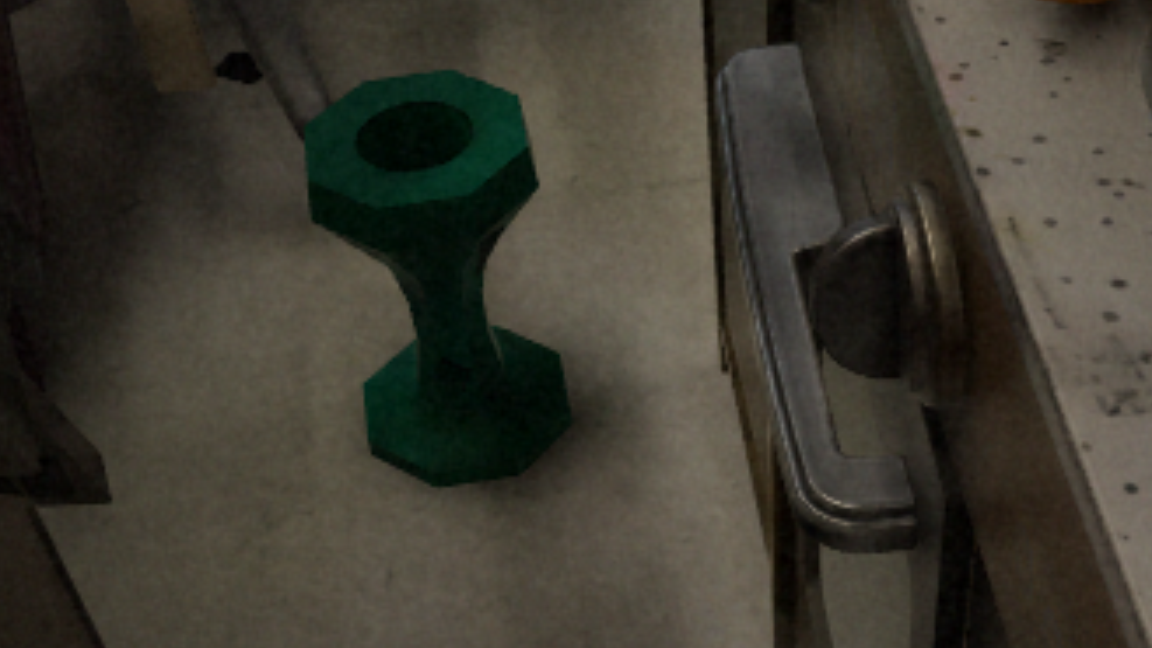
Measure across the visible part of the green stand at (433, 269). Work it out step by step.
Actual size ≈ 24.6 cm
Edges: (406, 73), (464, 482)
Apparent size = √((464 − 406)² + (482 − 73)²) = 413 px
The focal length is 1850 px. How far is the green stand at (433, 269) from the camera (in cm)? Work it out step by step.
Distance = focal length × actual size / apparent size = 1850 × 24.6 / 413 = 110.2 cm
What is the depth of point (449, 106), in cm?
105.3
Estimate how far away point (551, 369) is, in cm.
119.1
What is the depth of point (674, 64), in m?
1.447
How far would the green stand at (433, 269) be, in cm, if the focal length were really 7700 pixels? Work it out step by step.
Distance = focal length × actual size / apparent size = 7700 × 24.6 / 413 = 458.6 cm
